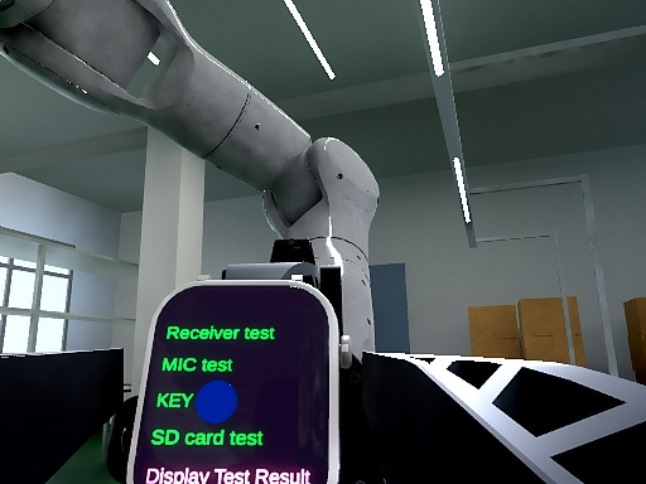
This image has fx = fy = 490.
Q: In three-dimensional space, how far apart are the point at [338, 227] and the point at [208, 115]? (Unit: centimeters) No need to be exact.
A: 16 cm.
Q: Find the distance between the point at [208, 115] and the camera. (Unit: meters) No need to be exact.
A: 0.46 m.
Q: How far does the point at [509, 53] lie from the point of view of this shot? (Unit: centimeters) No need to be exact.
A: 163 cm.
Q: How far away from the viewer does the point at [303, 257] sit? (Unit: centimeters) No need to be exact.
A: 21 cm.
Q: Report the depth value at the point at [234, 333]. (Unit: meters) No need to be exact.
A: 0.09 m.
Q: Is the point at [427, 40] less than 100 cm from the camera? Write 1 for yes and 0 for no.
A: 0
